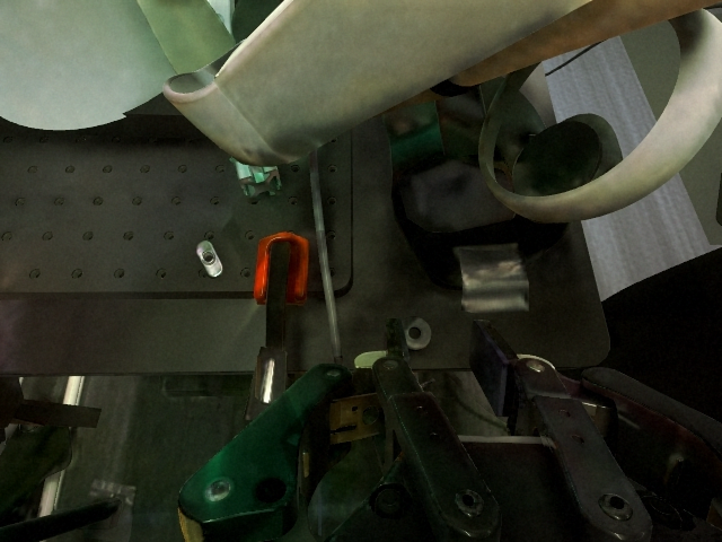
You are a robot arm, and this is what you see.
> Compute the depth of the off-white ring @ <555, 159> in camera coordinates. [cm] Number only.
18.7
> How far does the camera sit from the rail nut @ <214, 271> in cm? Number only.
22.9
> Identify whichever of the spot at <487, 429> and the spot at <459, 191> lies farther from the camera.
spot at <487, 429>
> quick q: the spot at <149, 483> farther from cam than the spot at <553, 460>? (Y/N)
Y
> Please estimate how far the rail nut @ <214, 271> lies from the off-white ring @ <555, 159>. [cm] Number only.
19.4
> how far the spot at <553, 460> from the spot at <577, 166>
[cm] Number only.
14.2
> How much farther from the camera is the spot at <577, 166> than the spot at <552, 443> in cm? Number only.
9.3
